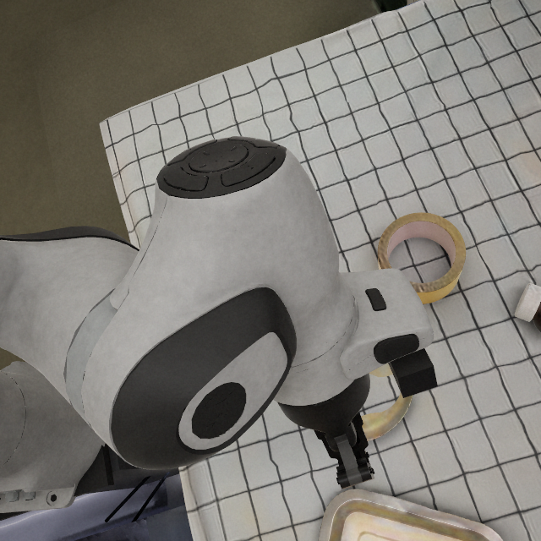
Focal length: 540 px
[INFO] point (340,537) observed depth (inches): 22.8
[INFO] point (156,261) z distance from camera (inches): 10.4
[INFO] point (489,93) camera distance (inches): 28.1
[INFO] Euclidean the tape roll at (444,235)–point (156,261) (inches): 17.6
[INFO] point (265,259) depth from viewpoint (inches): 10.8
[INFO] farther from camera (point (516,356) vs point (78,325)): point (516,356)
